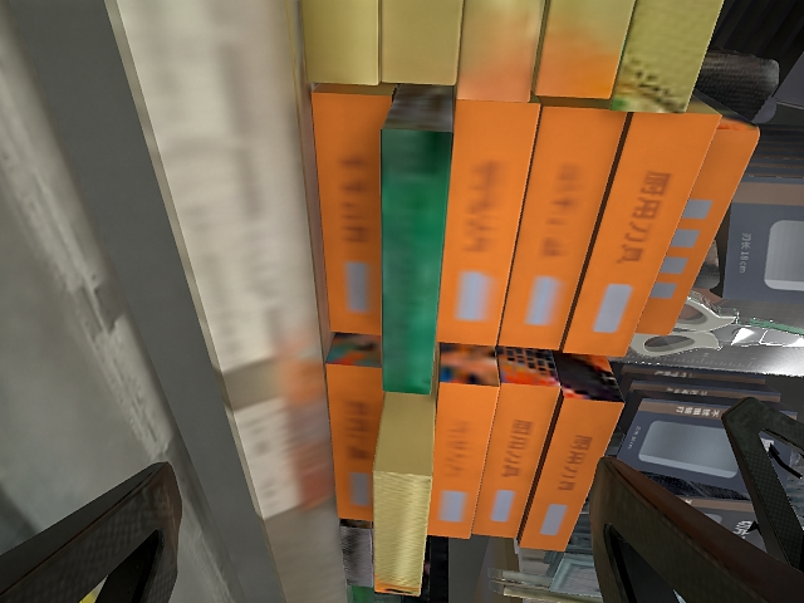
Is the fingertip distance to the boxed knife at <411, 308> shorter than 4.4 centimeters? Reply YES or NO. NO
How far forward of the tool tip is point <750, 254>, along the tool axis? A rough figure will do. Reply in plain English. The forward distance from the fingertips along the tool axis to point <750, 254> is 26 centimeters.
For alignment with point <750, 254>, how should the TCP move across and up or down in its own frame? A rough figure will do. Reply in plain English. The alignment correction needed for point <750, 254> in the gripper frame is 27 centimeters right and 4 centimeters down.
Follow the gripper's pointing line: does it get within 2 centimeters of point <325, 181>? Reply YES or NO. NO
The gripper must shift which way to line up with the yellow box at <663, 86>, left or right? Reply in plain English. In this image, the yellow box at <663, 86> sits on the gripper's right.
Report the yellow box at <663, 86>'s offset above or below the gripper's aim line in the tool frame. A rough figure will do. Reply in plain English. In the end effector frame, the vertical misalignment between the approach axis and the yellow box at <663, 86> is 7 centimeters up.
